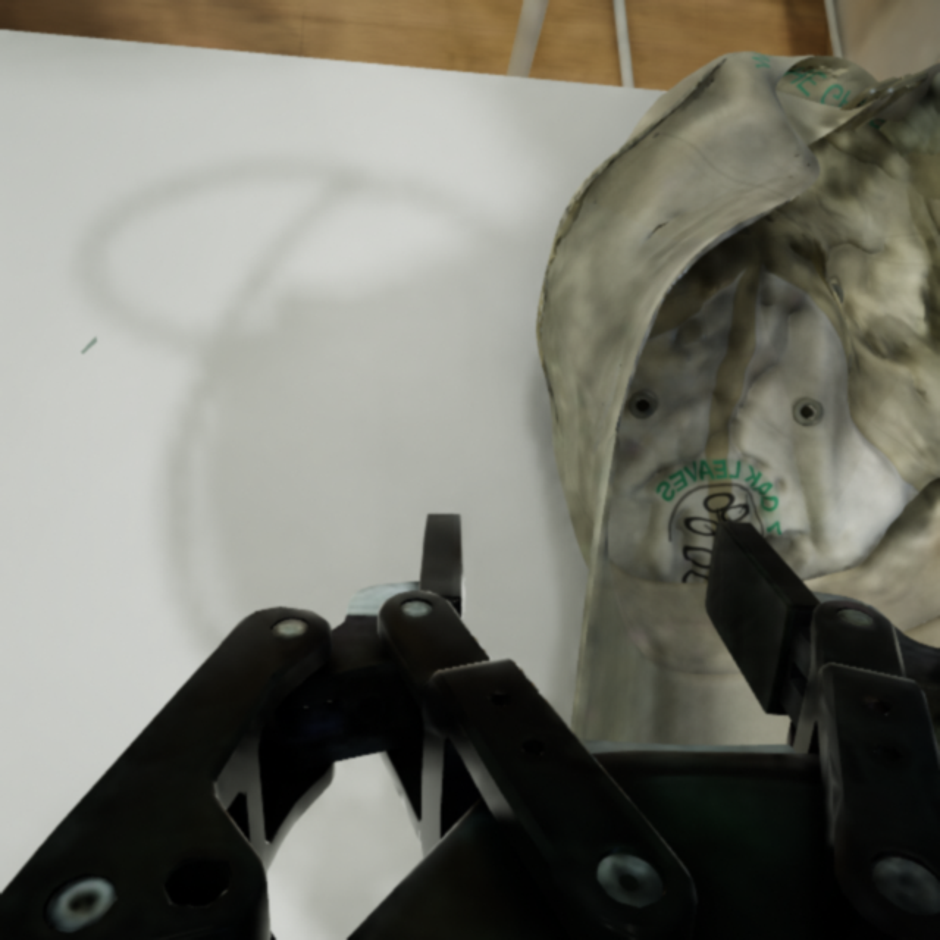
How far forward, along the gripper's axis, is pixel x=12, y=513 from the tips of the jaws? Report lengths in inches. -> Approx. 2.6 in
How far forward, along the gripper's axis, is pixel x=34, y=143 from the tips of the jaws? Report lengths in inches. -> Approx. 5.0 in
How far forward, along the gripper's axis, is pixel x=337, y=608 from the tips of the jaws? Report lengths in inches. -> Approx. 2.2 in
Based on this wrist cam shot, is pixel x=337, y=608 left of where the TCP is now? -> Yes
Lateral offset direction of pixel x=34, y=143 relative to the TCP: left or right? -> Left
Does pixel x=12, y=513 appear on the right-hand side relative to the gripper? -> No
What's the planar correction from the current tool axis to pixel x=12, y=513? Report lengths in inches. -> Left by 6.3 in, down by 0.7 in
